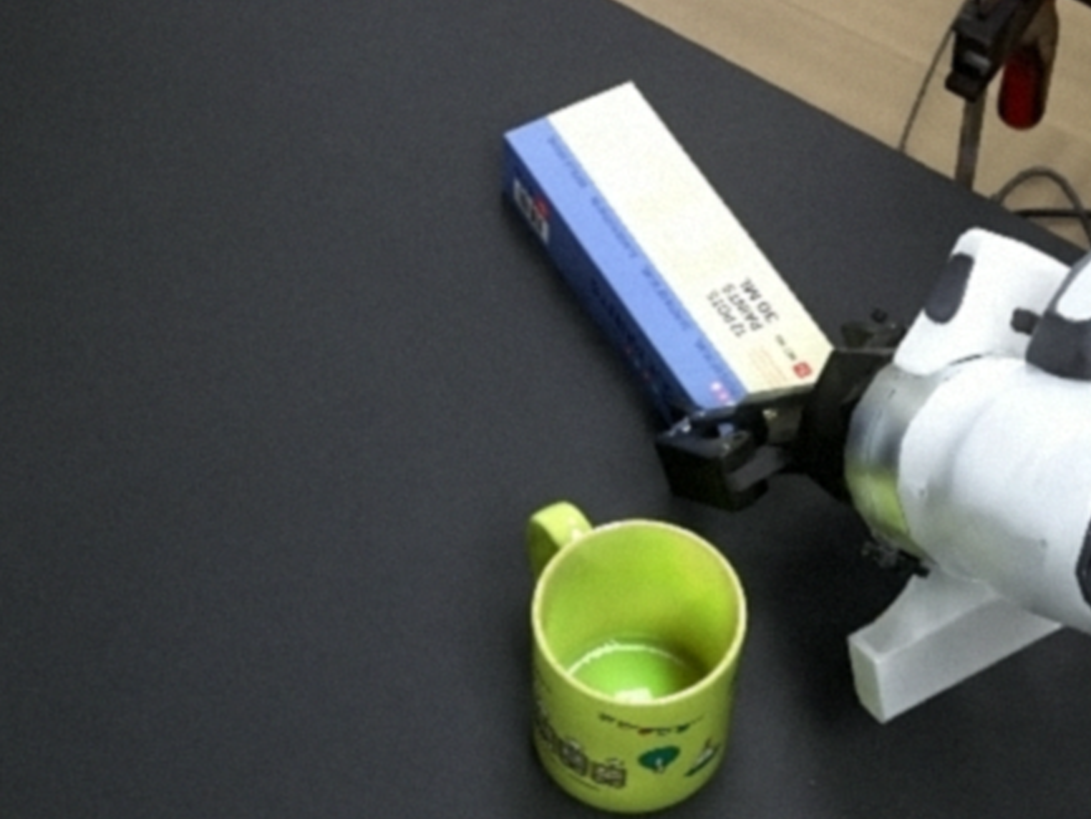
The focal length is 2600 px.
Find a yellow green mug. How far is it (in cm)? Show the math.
Pixel: (613, 744)
Edges: (634, 519), (642, 811)
Apparent size = √((642 − 634)² + (811 − 519)²) = 292 px
Real size ≈ 12.4 cm
Distance = focal length × real size / apparent size = 2600 × 12.4 / 292 = 110.4 cm
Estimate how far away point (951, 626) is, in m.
1.055
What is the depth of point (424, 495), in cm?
117.8
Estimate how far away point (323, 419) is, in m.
1.199
